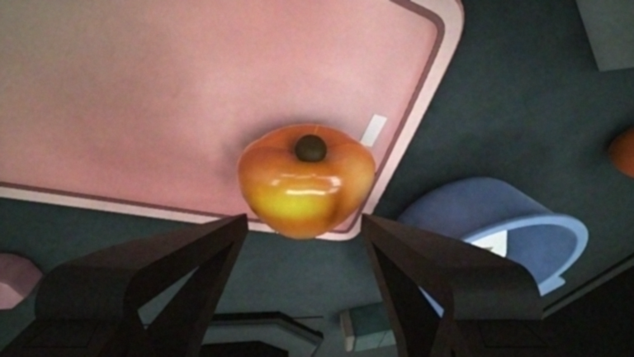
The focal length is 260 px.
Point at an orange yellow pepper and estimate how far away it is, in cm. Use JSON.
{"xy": [333, 169], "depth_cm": 9.2}
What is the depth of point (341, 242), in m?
0.200
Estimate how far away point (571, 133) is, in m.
0.162
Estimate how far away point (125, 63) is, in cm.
9.6
